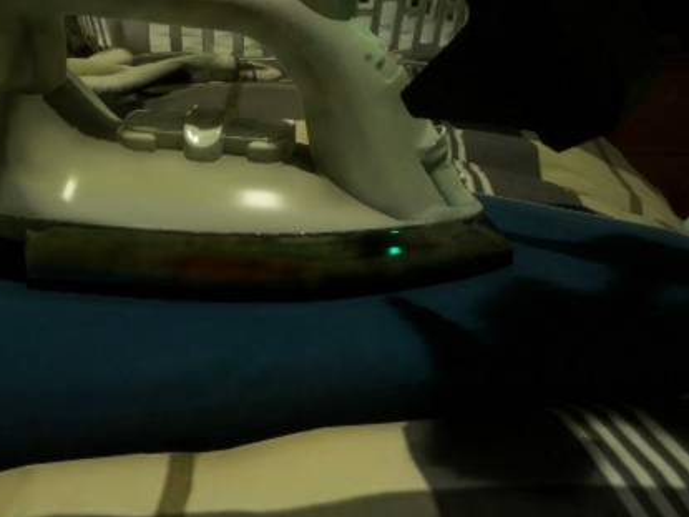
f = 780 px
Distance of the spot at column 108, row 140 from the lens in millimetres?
343 mm.

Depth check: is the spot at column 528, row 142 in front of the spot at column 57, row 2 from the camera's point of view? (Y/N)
N.

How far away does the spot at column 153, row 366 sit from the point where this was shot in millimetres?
284 mm.

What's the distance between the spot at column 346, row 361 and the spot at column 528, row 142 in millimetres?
359 mm.

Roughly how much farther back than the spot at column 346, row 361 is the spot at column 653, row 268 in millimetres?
80 mm.

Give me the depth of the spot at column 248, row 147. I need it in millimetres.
334 mm.

